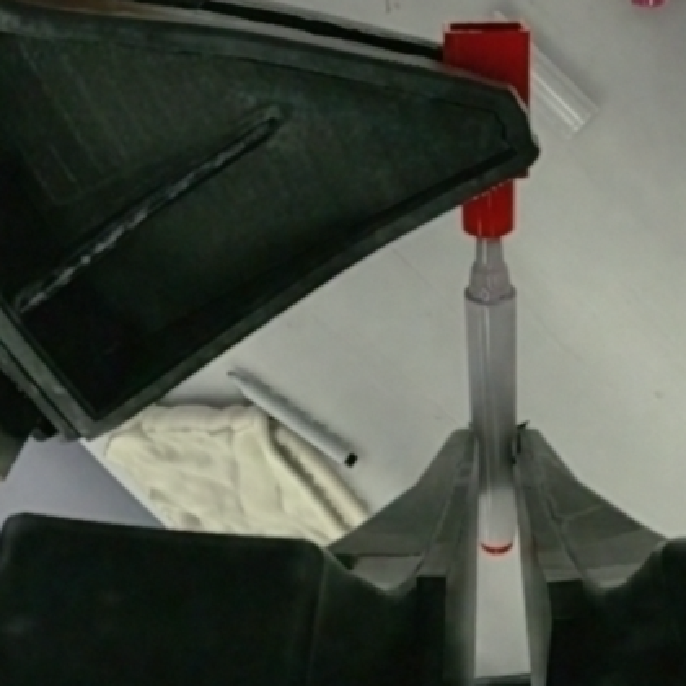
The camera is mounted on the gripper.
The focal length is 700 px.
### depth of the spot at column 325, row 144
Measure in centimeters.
9.6 cm, roughly.

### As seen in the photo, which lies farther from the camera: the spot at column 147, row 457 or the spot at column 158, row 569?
The farther one is the spot at column 147, row 457.

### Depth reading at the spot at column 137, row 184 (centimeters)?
Depth: 10.1 cm.

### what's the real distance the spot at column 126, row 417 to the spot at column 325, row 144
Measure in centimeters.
It's about 4.9 cm.

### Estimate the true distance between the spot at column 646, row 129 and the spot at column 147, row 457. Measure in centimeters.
Estimated: 41.9 cm.

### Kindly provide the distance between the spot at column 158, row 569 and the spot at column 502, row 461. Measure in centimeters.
~11.1 cm

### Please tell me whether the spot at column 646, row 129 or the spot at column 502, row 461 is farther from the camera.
The spot at column 646, row 129 lies farther out.

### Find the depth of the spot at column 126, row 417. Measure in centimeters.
Estimated at 10.1 cm.

